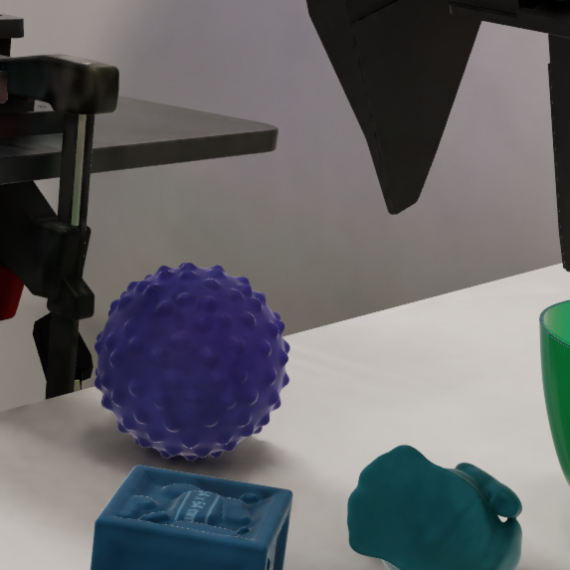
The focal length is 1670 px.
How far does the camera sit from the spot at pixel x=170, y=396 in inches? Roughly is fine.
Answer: 27 inches
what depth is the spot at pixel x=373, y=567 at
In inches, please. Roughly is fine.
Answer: 25 inches
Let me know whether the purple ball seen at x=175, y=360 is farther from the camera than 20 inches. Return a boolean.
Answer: true
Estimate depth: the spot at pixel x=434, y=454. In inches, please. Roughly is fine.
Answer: 30 inches
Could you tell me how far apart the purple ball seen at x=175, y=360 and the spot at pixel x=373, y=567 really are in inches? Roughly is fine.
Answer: 5 inches
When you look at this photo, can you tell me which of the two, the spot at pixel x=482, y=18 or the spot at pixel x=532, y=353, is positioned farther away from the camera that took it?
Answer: the spot at pixel x=532, y=353
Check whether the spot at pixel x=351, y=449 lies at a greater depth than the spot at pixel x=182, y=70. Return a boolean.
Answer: false
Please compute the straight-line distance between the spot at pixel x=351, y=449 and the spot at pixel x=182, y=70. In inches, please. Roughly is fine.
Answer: 32 inches
